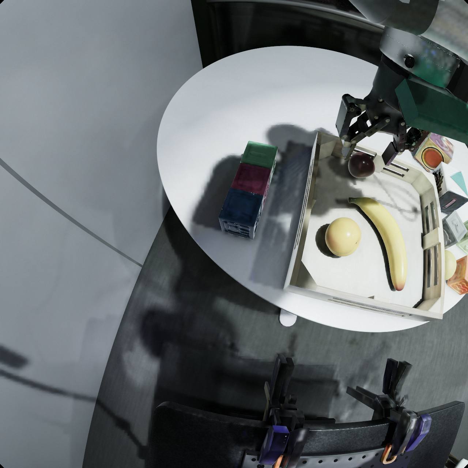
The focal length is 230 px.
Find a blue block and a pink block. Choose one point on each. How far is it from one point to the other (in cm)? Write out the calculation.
Blue block: at (234, 210), depth ≈ 32.7 cm
Pink block: at (247, 172), depth ≈ 35.2 cm
Difference across the image ≈ 6.7 cm
Depth difference = 35.2 - 32.7 = 2.5 cm
Straight-line distance = sqrt(difference across the image^2 + depth difference^2) = sqrt(6.7^2 + 2.5^2) = 7.2 cm
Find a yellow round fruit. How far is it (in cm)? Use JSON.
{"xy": [340, 237], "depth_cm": 29.4}
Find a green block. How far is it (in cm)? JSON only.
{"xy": [263, 151], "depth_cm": 37.1}
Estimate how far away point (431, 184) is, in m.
0.33
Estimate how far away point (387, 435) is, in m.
0.20
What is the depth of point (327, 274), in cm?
33.0
